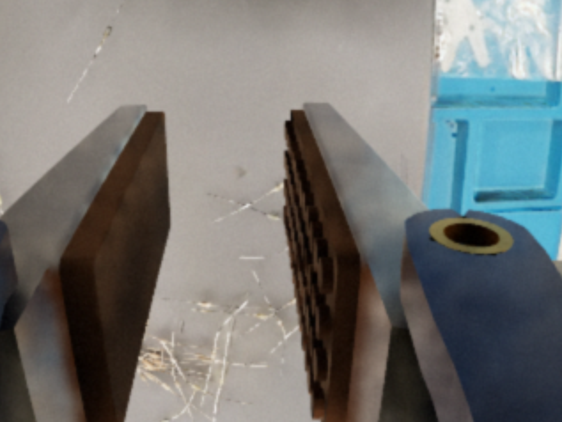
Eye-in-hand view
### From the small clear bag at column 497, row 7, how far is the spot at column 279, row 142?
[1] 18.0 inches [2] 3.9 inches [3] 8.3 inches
2

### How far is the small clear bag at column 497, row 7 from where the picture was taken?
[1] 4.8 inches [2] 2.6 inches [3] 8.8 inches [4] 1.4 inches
3

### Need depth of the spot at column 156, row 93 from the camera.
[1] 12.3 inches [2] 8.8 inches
2

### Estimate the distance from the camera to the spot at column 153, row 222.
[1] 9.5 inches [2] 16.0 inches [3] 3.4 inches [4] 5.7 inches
3

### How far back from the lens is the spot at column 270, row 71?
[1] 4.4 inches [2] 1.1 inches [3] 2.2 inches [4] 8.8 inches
4

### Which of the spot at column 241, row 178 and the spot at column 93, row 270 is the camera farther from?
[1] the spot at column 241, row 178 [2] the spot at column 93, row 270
1

